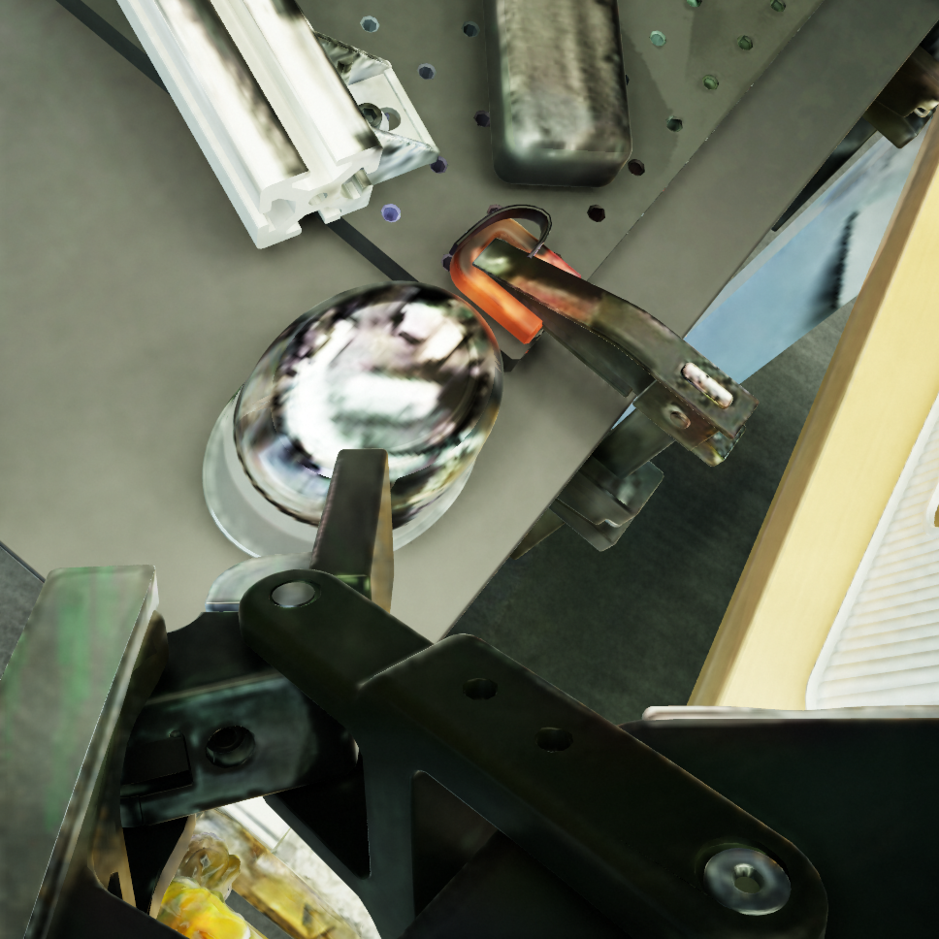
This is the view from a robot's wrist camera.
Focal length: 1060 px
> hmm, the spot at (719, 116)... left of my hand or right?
The spot at (719, 116)? right.
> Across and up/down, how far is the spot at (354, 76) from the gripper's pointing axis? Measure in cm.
It's 6.8 cm left and 3.9 cm up.
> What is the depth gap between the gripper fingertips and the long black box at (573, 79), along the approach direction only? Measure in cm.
20.9 cm or so.
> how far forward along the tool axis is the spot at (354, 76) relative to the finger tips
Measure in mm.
215 mm forward.
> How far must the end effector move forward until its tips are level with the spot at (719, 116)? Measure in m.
0.249 m from the fingertips.
